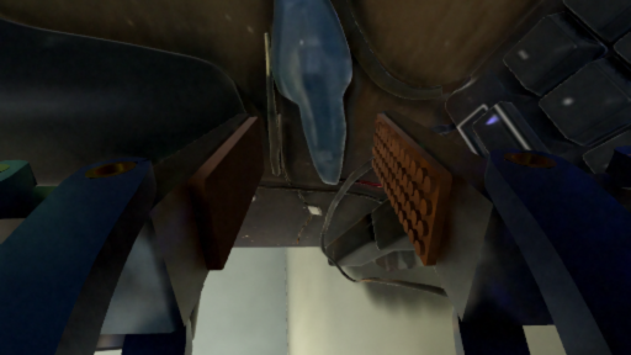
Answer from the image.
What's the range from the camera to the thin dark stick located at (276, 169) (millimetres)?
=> Roughly 169 mm
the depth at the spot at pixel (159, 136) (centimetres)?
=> Roughly 9.0 cm
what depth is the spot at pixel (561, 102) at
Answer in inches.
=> Roughly 3.1 in
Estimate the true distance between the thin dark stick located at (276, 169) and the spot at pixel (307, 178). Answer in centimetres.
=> Roughly 3.0 cm
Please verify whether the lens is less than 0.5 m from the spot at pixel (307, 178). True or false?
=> True
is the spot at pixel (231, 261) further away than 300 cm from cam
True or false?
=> False
